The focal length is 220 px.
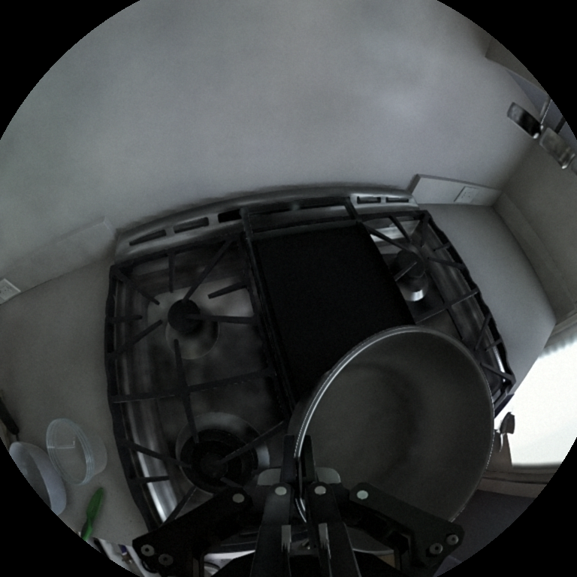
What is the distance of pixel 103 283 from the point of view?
370 millimetres

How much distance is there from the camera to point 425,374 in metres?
0.180

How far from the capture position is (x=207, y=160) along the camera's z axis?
1.094 feet

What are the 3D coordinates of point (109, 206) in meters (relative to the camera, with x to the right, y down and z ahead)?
(-0.354, -0.161, 0.322)

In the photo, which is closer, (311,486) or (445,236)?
(311,486)

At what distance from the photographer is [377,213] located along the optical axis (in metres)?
0.460

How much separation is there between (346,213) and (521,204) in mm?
951

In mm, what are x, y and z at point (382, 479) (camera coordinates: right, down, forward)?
(100, 202, 160)

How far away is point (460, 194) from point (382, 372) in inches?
29.65

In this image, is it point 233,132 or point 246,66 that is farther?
point 233,132

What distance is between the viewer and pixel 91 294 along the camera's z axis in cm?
35.5

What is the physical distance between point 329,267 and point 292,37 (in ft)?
1.229

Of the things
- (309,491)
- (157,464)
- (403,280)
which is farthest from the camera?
(403,280)

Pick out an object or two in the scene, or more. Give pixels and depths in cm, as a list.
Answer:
- clear plastic container (89,439): 19.4 cm

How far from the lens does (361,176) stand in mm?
467

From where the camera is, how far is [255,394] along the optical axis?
33.8cm

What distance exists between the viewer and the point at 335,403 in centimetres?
19.9

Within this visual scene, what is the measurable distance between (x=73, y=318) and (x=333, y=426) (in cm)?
53.5
